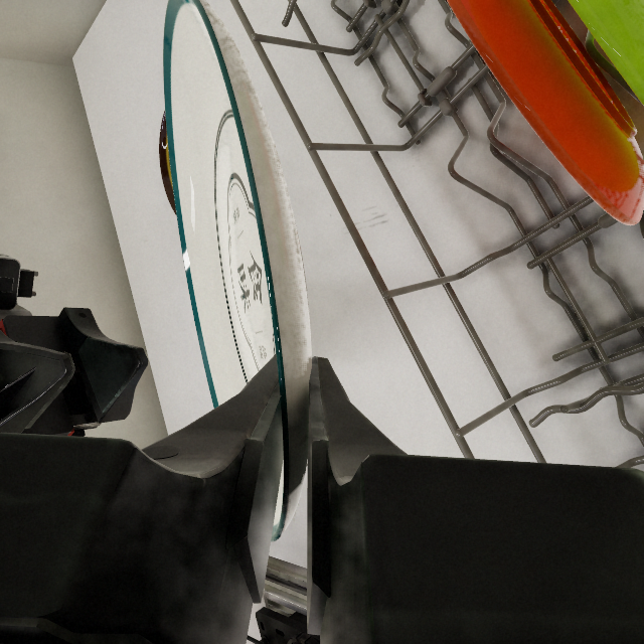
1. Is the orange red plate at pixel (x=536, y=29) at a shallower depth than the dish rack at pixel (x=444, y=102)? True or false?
true
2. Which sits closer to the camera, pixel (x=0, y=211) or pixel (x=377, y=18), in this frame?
pixel (x=377, y=18)
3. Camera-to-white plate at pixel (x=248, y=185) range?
168 millimeters
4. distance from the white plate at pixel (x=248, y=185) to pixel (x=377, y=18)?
251 millimeters
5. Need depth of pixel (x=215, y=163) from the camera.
213 millimeters
